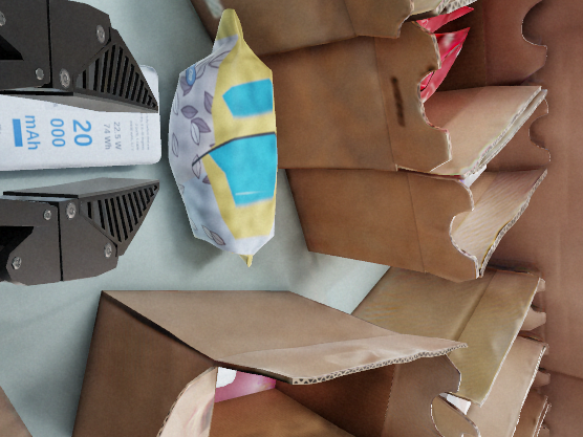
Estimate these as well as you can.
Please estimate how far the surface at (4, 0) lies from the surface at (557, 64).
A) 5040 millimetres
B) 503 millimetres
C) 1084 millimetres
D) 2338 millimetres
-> B
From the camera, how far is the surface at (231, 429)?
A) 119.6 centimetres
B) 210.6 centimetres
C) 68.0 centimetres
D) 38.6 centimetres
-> D
